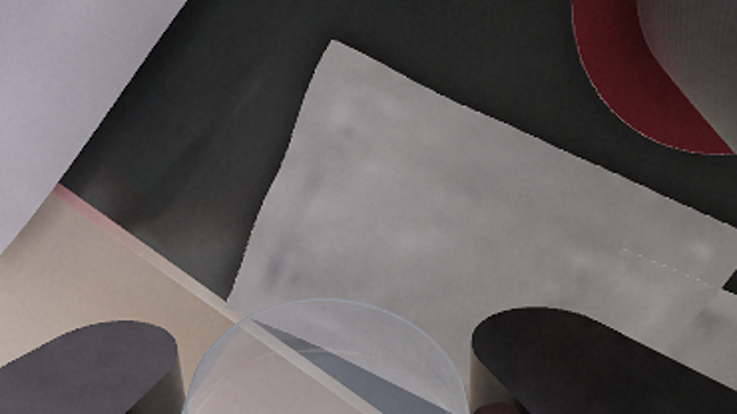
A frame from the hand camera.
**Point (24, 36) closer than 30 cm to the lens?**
yes

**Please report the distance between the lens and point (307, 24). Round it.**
19 cm

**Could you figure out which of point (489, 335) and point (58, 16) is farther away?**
point (58, 16)

